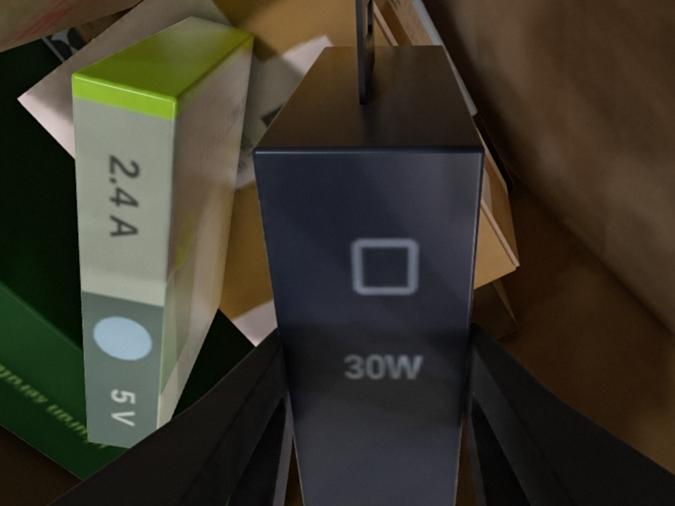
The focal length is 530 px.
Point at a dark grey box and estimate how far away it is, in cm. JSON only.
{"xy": [397, 280], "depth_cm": 9.2}
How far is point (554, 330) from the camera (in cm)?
25.8
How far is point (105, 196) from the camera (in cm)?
11.3
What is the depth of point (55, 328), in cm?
18.8
